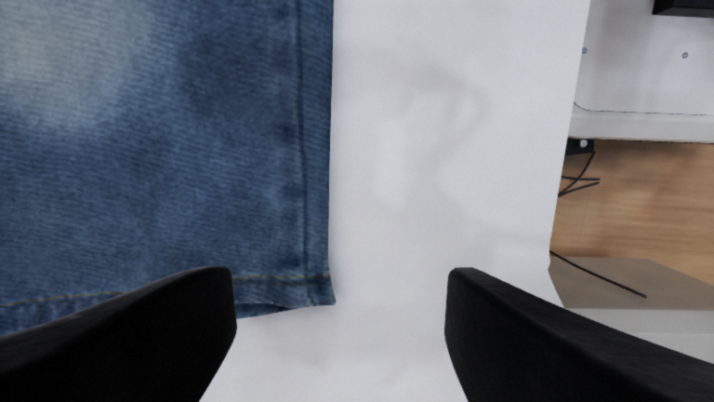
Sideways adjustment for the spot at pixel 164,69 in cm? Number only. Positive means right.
-7.2

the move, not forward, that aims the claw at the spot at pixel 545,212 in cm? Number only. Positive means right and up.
(+9.3, +0.7)

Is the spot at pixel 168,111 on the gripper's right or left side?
left

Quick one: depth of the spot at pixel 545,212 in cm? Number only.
14.1

